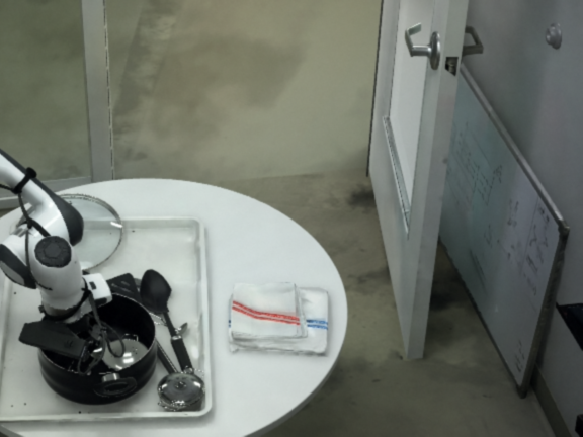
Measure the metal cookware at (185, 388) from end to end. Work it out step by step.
Real size ≈ 9.2 cm
Opposite edges: (157, 388), (203, 388)
Size in pixels = 203 − 157 = 46 px
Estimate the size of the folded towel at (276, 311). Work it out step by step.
Real size ≈ 15.8 cm
Opposite edges: (232, 311), (303, 311)
Size in pixels = 303 − 232 = 71 px
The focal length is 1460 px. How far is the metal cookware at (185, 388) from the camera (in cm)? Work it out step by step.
Distance from the camera = focal length × real size / size in pixels = 1460 × 9.2 / 46 = 292.0 cm
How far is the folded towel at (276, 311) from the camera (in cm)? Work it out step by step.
Distance from the camera = focal length × real size / size in pixels = 1460 × 15.8 / 71 = 324.9 cm
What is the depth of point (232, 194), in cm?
350.2
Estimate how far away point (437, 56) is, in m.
3.477
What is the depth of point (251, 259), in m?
3.312
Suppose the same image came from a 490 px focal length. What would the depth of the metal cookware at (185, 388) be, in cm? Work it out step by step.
Distance from the camera = focal length × real size / size in pixels = 490 × 9.2 / 46 = 98.0 cm
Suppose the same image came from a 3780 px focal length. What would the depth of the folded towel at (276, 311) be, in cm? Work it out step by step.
Distance from the camera = focal length × real size / size in pixels = 3780 × 15.8 / 71 = 841.2 cm
